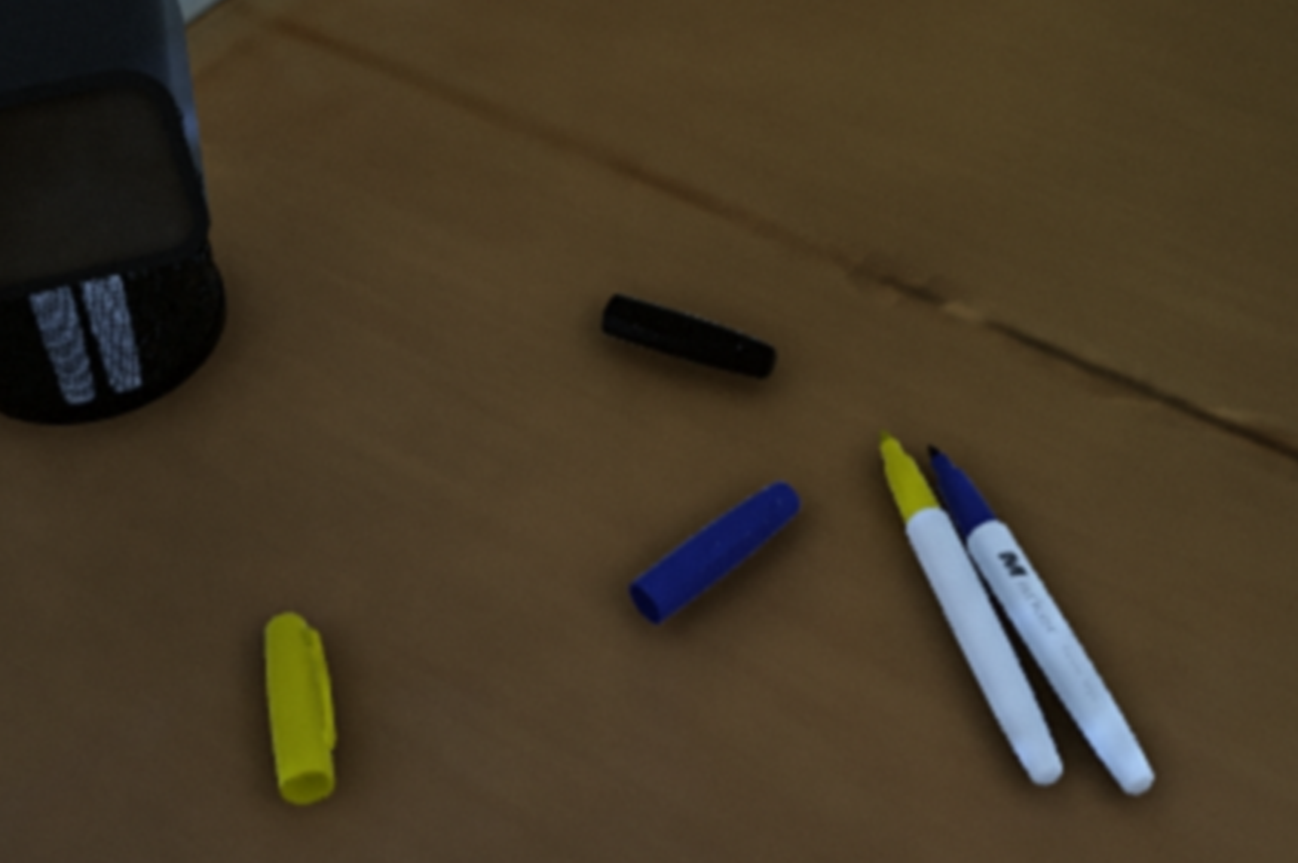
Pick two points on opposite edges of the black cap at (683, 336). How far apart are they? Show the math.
Actual size ≈ 5.5 cm
Edges: (603, 312), (775, 364)
Apparent size = √((775 - 603)² + (364 - 312)²) = 180 px
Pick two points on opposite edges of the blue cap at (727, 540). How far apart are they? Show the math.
Actual size ≈ 5.4 cm
Edges: (637, 608), (795, 490)
Apparent size = √((795 - 637)² + (608 - 490)²) = 197 px
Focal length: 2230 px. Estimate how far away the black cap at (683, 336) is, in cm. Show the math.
Depth = focal length × actual size / apparent size = 2230 × 5.5 / 180 = 68.1 cm
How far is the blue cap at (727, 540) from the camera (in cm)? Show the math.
Depth = focal length × actual size / apparent size = 2230 × 5.4 / 197 = 61.1 cm
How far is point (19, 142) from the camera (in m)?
0.447
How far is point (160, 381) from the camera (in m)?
0.657
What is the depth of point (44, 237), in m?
0.461
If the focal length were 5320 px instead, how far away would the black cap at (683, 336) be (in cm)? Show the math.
Depth = focal length × actual size / apparent size = 5320 × 5.5 / 180 = 162.6 cm
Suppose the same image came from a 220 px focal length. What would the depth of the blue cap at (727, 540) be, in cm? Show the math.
Depth = focal length × actual size / apparent size = 220 × 5.4 / 197 = 6.0 cm
